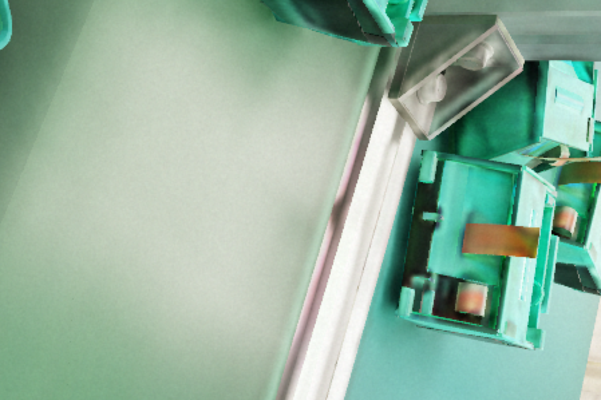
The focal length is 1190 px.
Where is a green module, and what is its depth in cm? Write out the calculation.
Location: (490, 276)
Endpoints: (467, 338), (496, 161)
Size in pixels = √((496 − 467)² + (338 − 161)²) = 179 px
Real size ≈ 7.5 cm
Distance = focal length × real size ÷ size in pixels = 1190 × 7.5 ÷ 179 = 49.9 cm
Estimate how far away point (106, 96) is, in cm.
35.7
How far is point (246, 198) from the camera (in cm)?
42.4
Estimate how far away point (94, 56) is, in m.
0.352
